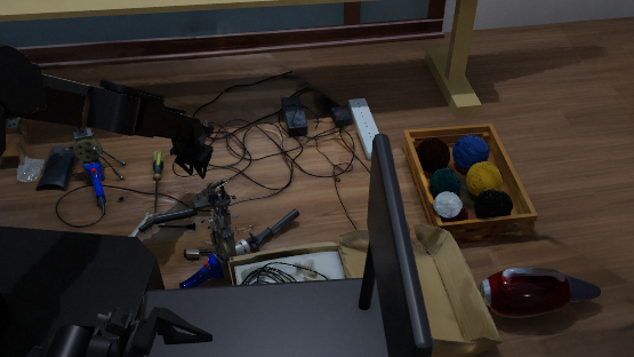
Actual length of the red handheld vacuum cleaner at 542,296, please. Answer in a sentence. Answer: I'd guess 0.33 m.
